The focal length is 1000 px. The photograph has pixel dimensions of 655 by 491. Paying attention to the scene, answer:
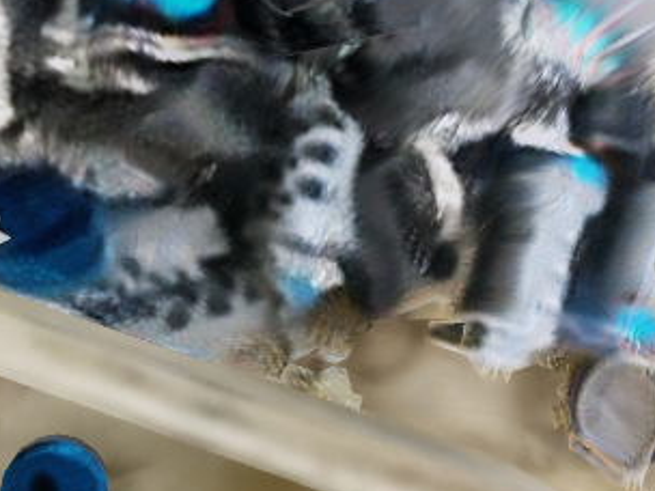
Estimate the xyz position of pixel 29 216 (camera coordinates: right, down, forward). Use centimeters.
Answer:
(-3.9, -0.4, 12.6)

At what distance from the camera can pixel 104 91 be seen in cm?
11.8

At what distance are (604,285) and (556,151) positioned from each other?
0.067ft

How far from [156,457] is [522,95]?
73mm

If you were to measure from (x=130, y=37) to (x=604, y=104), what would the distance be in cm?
7.7

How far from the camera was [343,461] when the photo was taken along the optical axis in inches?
4.61

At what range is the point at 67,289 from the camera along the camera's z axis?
0.13m

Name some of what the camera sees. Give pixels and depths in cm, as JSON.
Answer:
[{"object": "blue cap", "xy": [50, 472], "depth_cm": 13.7}]

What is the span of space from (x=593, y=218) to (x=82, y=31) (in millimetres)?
79

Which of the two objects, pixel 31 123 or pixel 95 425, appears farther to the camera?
pixel 95 425

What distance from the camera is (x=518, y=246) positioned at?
0.480 feet

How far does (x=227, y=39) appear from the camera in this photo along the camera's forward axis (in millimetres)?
114

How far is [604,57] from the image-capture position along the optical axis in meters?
0.14

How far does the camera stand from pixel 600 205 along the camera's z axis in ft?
0.50

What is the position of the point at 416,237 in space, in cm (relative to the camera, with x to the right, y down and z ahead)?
(1.2, -0.1, 14.1)

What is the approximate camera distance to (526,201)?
0.462 feet

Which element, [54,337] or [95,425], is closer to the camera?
[54,337]
